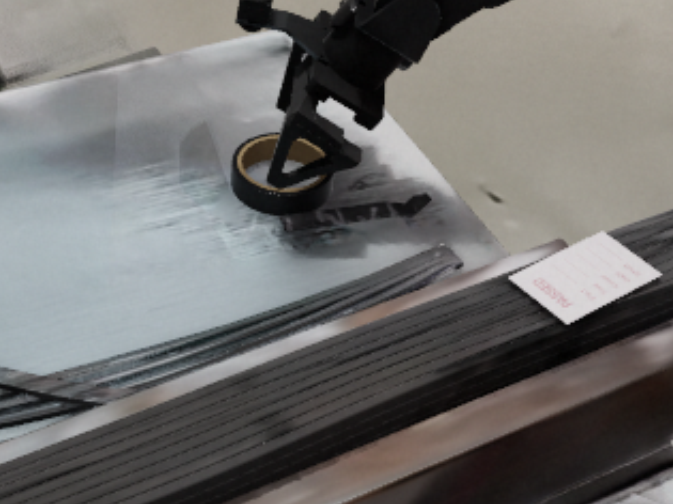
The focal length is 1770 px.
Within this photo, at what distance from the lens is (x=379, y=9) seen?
1.316 m

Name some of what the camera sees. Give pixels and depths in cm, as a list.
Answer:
- paper label (567, 278): 122.0 cm
- metal guide bar (543, 421): 116.1 cm

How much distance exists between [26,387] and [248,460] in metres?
0.236

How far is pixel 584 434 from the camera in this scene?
119.9 centimetres

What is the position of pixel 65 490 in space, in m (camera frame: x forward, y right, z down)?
(1.042, -0.160, 0.141)

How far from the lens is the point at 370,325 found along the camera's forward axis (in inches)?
46.31

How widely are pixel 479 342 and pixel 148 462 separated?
24.1cm

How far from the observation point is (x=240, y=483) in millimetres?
1082

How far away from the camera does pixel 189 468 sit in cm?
106.4

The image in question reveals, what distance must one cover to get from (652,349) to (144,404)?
13.61 inches

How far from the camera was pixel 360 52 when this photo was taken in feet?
4.406

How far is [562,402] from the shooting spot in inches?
46.19

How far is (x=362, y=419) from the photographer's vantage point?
1.119 meters

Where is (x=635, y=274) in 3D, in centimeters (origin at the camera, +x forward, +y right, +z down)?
(122.9, 20.1, 1.5)

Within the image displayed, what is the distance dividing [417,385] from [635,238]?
22.6 centimetres
